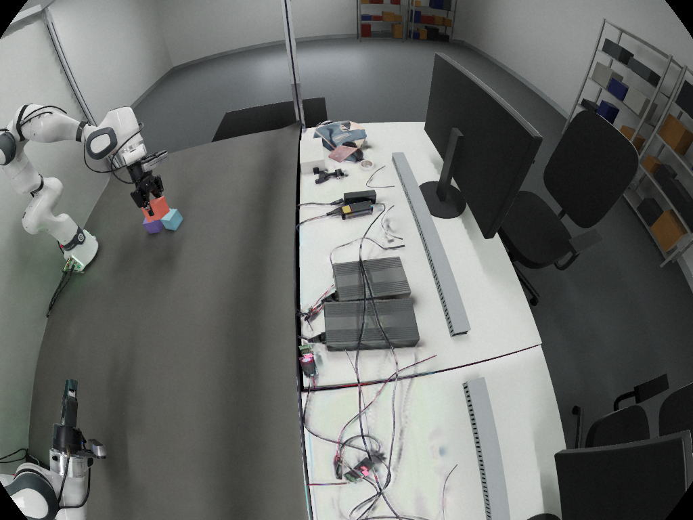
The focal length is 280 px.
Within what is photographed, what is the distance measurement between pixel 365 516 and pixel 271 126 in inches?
71.06

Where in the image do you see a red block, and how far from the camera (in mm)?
(156,206), 729 mm

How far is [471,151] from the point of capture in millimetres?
734

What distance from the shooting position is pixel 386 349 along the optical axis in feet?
2.35

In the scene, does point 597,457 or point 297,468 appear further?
point 297,468

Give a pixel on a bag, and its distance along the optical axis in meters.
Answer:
(355,137), 1.181 meters

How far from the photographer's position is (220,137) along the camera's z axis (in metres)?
1.49

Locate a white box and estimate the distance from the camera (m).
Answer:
[308, 154], 1.098 m

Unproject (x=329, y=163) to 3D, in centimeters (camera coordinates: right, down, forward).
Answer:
(-7.3, -41.0, 115.5)

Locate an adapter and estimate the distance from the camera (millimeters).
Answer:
[358, 196], 971 millimeters

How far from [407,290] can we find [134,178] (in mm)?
866

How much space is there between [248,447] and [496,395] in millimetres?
650

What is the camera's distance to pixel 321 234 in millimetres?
936

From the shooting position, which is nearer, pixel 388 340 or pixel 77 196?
pixel 388 340

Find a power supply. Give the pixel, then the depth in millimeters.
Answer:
(382, 288), 752 millimeters

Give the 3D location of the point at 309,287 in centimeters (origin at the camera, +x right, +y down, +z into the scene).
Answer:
(-10.8, 8.1, 82.6)

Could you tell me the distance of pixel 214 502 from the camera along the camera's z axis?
469 millimetres

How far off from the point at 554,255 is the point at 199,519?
1743 mm

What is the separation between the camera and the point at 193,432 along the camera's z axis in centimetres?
57.3

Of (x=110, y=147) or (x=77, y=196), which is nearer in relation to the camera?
(x=110, y=147)

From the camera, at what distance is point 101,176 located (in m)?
1.17

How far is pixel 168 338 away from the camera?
0.72 metres
